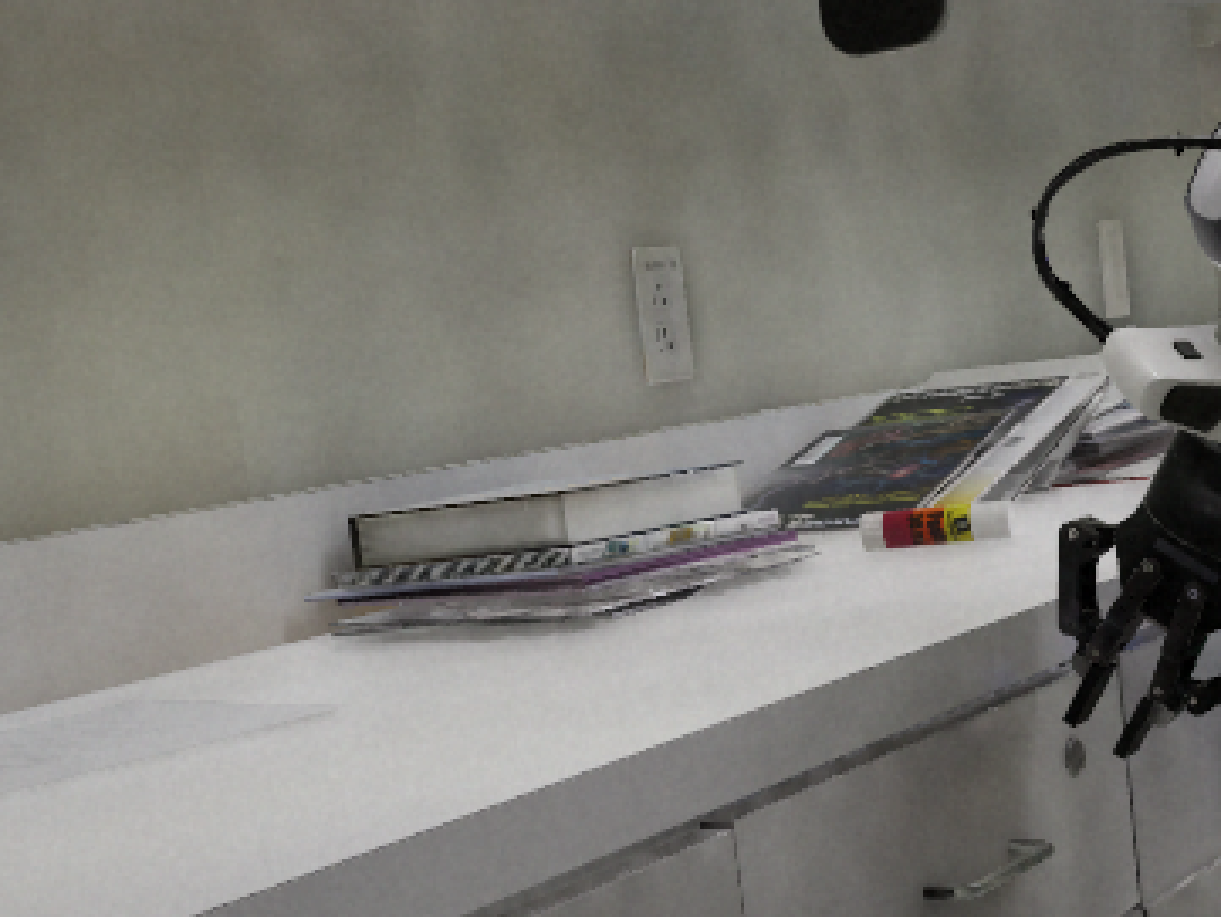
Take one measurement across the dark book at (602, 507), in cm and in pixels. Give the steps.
Actual size ~ 29.5 cm
Opposite edges: (351, 539), (740, 491)
Size in pixels = sqrt((740 - 351)**2 + (539 - 491)**2) = 392 px
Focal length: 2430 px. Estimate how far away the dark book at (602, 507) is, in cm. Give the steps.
Depth = focal length * actual size / size in pixels = 2430 * 29.5 / 392 = 182.9 cm
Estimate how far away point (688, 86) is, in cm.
219.5
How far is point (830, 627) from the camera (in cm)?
142.9
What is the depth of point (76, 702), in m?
1.523
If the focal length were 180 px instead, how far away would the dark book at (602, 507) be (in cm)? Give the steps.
Depth = focal length * actual size / size in pixels = 180 * 29.5 / 392 = 13.5 cm
